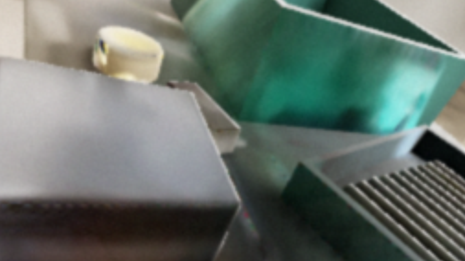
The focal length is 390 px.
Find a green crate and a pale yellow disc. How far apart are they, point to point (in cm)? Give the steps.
Green crate: at (296, 15), depth: about 35.5 cm
Pale yellow disc: at (140, 67), depth: about 38.8 cm
Offset across the image: about 15.4 cm
Depth offset = 38.8 - 35.5 = 3.3 cm
Total distance = sqrt(offset across the image^2 + depth offset^2) = sqrt(15.4^2 + 3.3^2) = 15.7 cm
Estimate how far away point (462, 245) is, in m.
0.35
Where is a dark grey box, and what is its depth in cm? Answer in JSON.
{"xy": [50, 181], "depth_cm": 16.4}
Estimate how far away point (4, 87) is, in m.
0.20
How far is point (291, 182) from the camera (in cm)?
32.4
